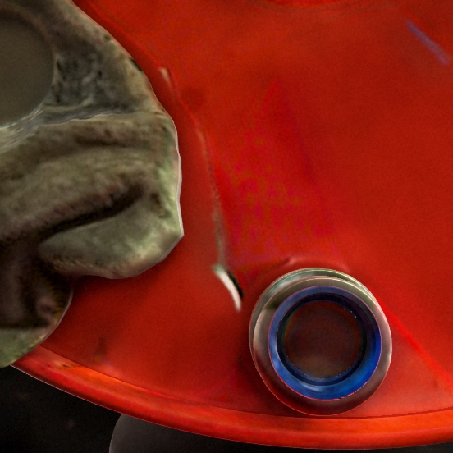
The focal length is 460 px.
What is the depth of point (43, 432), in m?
1.031
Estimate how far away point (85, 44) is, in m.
0.201
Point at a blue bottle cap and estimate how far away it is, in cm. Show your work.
Location: (318, 327)
Opposite edges: (324, 285), (324, 400)
Size in pixels = 400 - 285 = 115 px
Real size ≈ 4.1 cm
Distance = focal length · real size / size in pixels = 460 · 4.1 / 115 = 16.4 cm
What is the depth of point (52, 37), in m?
0.201
